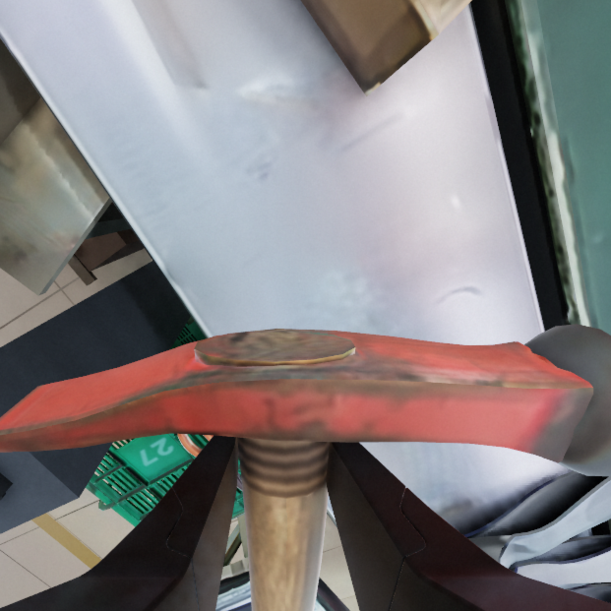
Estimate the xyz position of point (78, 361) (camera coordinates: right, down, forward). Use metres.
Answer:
(-0.256, 0.066, 0.314)

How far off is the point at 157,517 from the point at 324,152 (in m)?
0.182

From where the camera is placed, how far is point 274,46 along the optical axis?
0.170m

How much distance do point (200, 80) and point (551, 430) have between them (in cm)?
20.0

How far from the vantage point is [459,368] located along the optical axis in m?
0.087

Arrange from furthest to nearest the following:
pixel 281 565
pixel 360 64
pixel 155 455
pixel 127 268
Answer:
pixel 127 268, pixel 155 455, pixel 360 64, pixel 281 565

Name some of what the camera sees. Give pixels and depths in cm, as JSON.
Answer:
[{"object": "red hammer", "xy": [596, 428], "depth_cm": 8.5}]

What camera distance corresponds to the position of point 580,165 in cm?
23.0

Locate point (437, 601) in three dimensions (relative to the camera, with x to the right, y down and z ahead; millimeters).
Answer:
(19, 45, 46)

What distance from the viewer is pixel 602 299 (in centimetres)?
26.0

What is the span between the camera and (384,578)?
0.201 feet

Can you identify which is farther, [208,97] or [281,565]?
[208,97]

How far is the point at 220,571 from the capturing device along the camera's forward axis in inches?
2.81

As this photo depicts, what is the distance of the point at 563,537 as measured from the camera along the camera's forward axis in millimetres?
286

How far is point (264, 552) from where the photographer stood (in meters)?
0.097

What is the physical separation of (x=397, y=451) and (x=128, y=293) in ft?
1.470

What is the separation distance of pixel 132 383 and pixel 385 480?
0.224ft

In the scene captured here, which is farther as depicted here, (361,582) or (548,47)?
(548,47)
